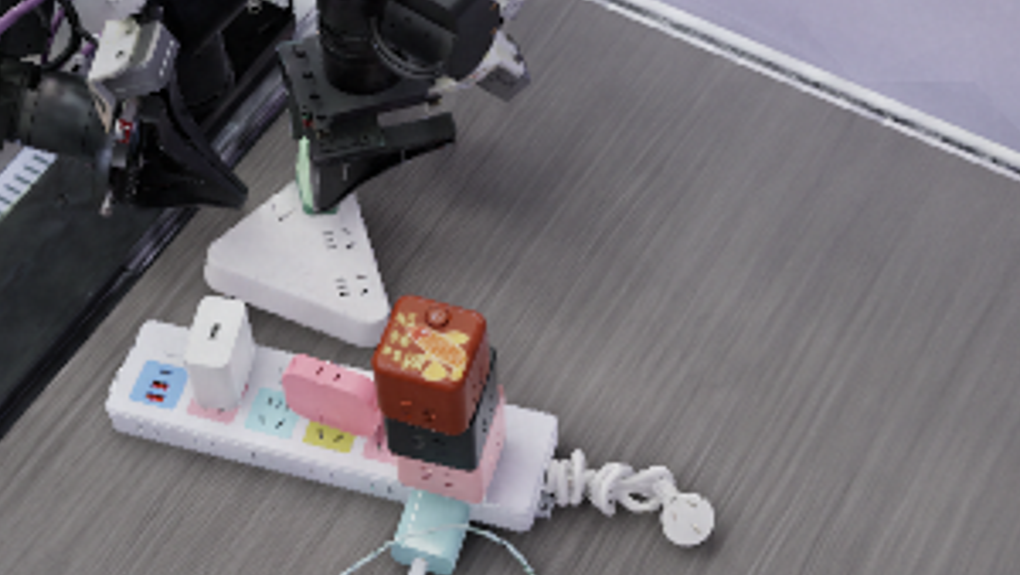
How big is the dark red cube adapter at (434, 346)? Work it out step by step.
Real span ≈ 7.6 cm
Edges: (413, 424), (447, 303)
Span in pixels = √((447 - 413)² + (424 - 303)²) = 126 px
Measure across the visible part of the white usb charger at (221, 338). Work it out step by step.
Real span ≈ 7.5 cm
Edges: (210, 407), (228, 299)
Span in pixels = √((228 - 210)² + (407 - 299)²) = 109 px
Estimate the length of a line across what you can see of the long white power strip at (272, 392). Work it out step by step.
Real span ≈ 8.3 cm
Edges: (255, 465), (283, 351)
Span in pixels = √((283 - 255)² + (465 - 351)²) = 117 px
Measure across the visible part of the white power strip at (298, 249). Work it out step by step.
Real span ≈ 11.2 cm
Edges: (234, 225), (380, 280)
Span in pixels = √((380 - 234)² + (280 - 225)²) = 156 px
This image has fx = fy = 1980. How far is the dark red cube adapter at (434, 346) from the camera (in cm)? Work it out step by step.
Distance = focal length × real span / span in pixels = 1980 × 7.6 / 126 = 119.4 cm
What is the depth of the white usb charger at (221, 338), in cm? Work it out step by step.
Distance = focal length × real span / span in pixels = 1980 × 7.5 / 109 = 136.2 cm
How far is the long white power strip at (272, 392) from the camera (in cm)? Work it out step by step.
Distance = focal length × real span / span in pixels = 1980 × 8.3 / 117 = 140.5 cm
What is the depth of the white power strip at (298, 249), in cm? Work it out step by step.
Distance = focal length × real span / span in pixels = 1980 × 11.2 / 156 = 142.2 cm
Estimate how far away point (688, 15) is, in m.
1.624
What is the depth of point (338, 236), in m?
1.421
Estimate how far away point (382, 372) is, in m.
1.152
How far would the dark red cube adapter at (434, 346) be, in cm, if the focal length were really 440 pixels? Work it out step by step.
Distance = focal length × real span / span in pixels = 440 × 7.6 / 126 = 26.5 cm
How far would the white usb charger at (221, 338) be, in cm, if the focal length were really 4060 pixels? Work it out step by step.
Distance = focal length × real span / span in pixels = 4060 × 7.5 / 109 = 279.4 cm
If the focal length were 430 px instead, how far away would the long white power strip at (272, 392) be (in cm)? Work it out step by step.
Distance = focal length × real span / span in pixels = 430 × 8.3 / 117 = 30.5 cm
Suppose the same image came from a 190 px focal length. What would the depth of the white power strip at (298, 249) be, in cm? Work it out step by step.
Distance = focal length × real span / span in pixels = 190 × 11.2 / 156 = 13.6 cm
